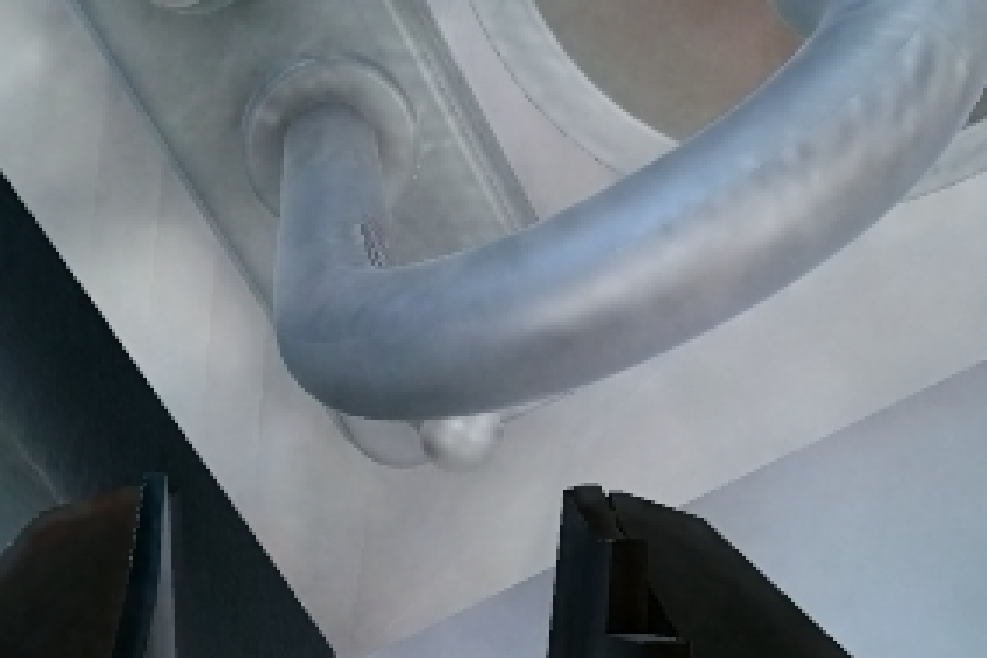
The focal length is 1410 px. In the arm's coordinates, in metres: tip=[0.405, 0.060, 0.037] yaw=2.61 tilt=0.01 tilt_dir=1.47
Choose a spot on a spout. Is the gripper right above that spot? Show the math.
Spout: pixel (348, 341)
Going straight down, the gripper lands at: (352, 396)
Error right in the picture: about -0.001 m
Error up in the picture: about 0.008 m
Picture right, in the arm's axes = (cos(yaw), sin(yaw)) = (cos(2.61), sin(2.61)) = (-0.862, 0.507)
Picture up, in the arm's axes = (-sin(yaw), cos(yaw)) = (-0.507, -0.862)
Move = error right * picture right + error up * picture up = -0.001 * (-0.862, 0.507) + 0.008 * (-0.507, -0.862) = (-0.003, -0.007) m
Target = tip + move = (0.405, 0.060) + (-0.003, -0.007) = (0.402, 0.053) m
Length of the move = sqrt((-0.003)^2 + (-0.007)^2) = 0.008 m
Lined up (within 0.02 m)? 0.008 < 0.02, so yes
